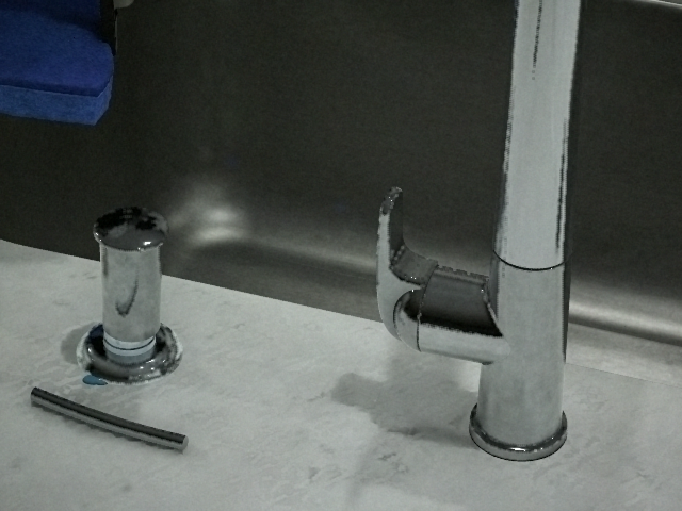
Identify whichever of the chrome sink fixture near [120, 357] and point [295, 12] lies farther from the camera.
point [295, 12]
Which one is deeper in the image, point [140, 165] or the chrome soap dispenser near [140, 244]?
point [140, 165]
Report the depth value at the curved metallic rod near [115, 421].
1.35 m
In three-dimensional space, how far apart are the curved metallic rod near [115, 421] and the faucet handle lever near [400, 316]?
0.15 m
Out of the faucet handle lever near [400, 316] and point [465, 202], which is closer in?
the faucet handle lever near [400, 316]
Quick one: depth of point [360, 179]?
1.88 m
